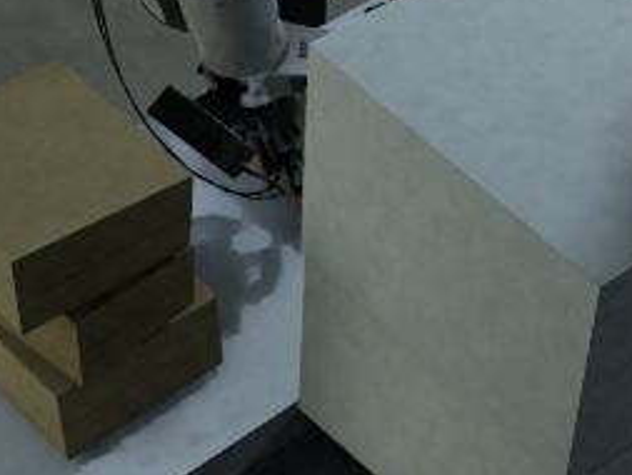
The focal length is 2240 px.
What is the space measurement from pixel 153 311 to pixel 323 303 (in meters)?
0.169

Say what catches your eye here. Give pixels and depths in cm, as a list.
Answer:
- white box (603, 201): 177.5 cm

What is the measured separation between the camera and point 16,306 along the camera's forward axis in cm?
202.4

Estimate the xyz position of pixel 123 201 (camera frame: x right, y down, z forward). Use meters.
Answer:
(-0.175, -0.033, 2.043)

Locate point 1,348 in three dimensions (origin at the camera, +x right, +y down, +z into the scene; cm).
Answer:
(-30.3, 10.7, 217.1)

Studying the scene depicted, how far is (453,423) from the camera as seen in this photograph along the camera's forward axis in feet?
6.620

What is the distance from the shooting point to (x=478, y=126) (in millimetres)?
1834

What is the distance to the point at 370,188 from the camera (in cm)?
192.6

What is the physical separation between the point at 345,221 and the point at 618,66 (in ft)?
0.922

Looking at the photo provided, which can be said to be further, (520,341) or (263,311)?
(263,311)

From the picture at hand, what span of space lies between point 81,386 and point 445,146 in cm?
50.0

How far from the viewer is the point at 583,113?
1.847 metres

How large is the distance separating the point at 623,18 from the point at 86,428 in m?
0.659

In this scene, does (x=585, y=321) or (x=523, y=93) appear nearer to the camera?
(x=585, y=321)

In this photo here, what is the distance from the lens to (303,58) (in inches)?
86.81

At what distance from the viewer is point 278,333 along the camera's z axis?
230.0 cm

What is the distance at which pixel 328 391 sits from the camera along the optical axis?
2.163m

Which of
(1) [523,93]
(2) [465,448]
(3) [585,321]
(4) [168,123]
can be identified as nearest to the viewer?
(3) [585,321]
